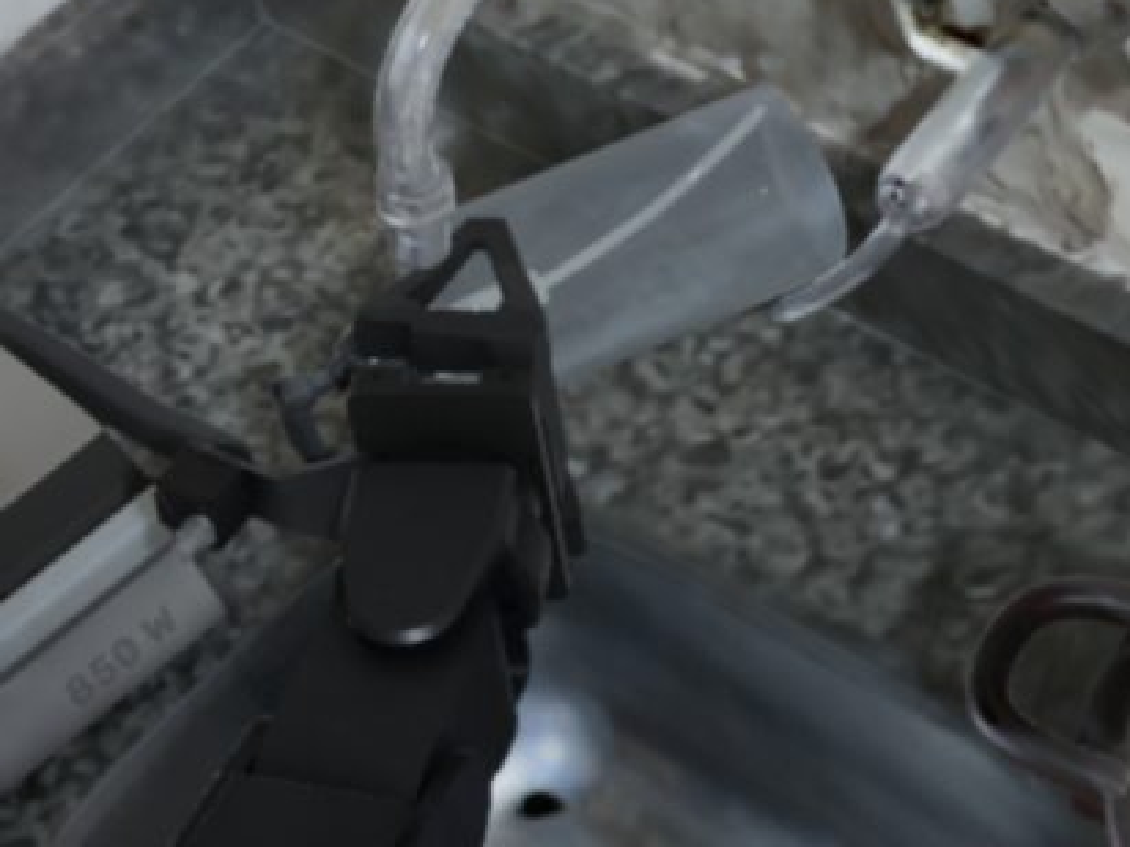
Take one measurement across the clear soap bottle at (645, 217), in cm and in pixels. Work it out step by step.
Actual size ~ 7.4 cm
Edges: (614, 142), (694, 331)
Apparent size = sqrt((694 - 614)**2 + (331 - 142)**2) = 205 px
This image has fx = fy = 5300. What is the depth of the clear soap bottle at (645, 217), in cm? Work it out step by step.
Distance from the camera = focal length * actual size / apparent size = 5300 * 7.4 / 205 = 191.3 cm
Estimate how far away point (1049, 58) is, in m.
1.906
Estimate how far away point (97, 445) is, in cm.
208.5
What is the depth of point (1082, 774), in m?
1.755
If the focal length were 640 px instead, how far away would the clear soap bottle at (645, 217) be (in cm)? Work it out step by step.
Distance from the camera = focal length * actual size / apparent size = 640 * 7.4 / 205 = 23.1 cm
